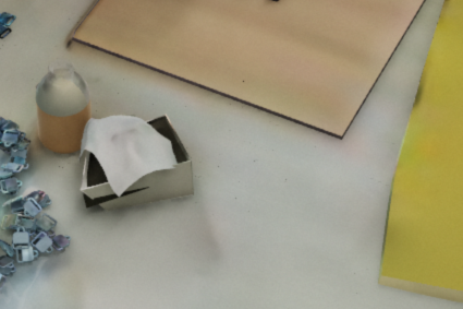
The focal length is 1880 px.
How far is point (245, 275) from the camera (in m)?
2.130
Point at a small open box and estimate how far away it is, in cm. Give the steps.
Pixel: (143, 169)
Endpoints: (83, 165), (189, 157)
Span in the image = √((189 - 83)² + (165 - 157)²) = 106 px
Physical span ≈ 12.5 cm
Distance = focal length · physical span / span in the image = 1880 · 12.5 / 106 = 221.7 cm
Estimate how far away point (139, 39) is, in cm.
240.4
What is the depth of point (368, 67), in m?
2.357
